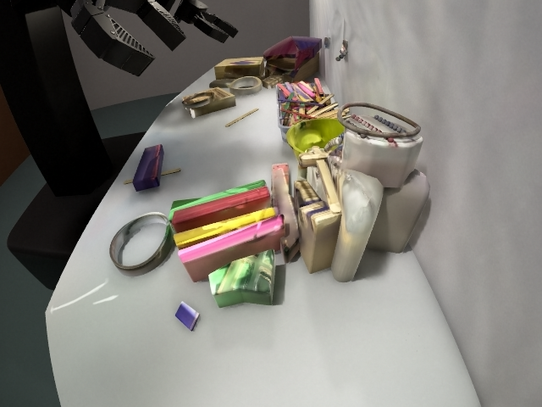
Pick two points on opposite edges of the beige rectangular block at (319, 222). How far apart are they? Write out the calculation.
Physical span ≈ 13.6 cm
Edge pixels: (312, 146), (324, 269)
Apparent span = √((324 - 312)² + (269 - 146)²) = 124 px
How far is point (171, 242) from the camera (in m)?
0.300
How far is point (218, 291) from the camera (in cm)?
22.1
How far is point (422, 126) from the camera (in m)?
0.230
